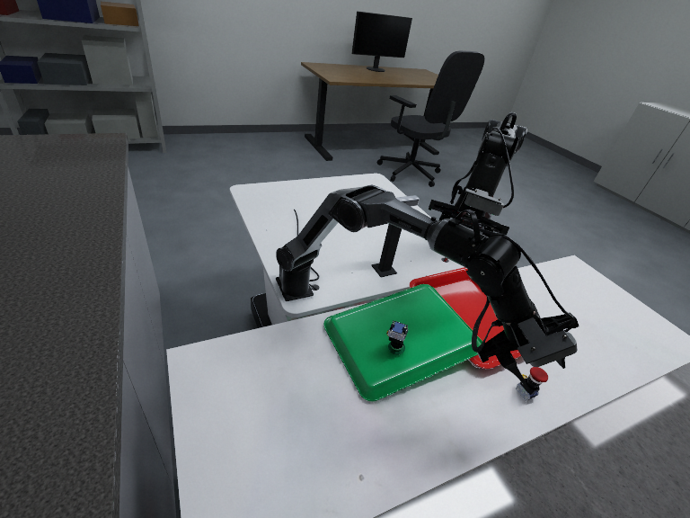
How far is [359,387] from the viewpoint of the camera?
2.533 feet

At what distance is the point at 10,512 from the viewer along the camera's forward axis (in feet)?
1.519

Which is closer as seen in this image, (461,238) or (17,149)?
(461,238)

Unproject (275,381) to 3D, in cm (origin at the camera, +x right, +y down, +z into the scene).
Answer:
(-14.5, 25.6, 76.3)

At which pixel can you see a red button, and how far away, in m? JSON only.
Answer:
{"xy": [534, 388], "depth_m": 0.788}

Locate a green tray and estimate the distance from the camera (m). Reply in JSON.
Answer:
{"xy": [429, 354], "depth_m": 0.812}

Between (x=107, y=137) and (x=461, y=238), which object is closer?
(x=461, y=238)

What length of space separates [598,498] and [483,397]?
0.258 metres

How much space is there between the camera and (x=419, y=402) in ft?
2.519

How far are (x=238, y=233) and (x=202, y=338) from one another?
897mm

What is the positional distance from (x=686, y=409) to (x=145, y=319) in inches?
57.34

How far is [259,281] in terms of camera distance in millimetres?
2099

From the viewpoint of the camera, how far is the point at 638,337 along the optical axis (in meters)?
1.014

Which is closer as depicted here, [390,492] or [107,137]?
[390,492]

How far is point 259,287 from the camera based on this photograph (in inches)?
81.01

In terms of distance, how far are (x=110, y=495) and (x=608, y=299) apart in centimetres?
132.0

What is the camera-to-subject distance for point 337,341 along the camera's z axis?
2.808 feet

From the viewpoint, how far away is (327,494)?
2.001ft

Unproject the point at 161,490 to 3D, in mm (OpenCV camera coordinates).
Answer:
(-495, 624, 987)

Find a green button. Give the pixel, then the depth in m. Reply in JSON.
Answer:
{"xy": [399, 348], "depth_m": 0.798}
